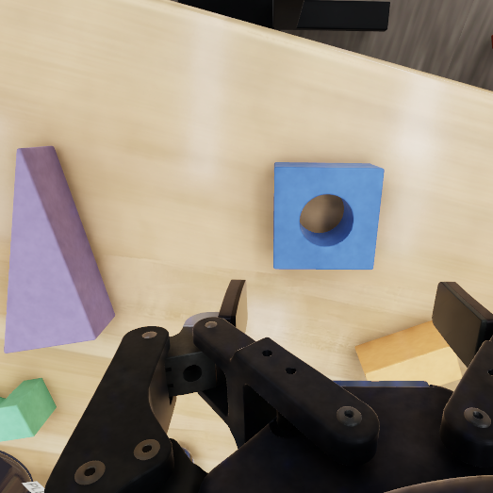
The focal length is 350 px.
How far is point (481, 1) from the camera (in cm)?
109.3
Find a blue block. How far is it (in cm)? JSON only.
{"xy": [363, 221], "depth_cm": 24.9}
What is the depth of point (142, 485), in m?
0.07
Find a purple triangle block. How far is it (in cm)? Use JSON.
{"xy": [68, 285], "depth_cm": 25.9}
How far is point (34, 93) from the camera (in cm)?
25.1
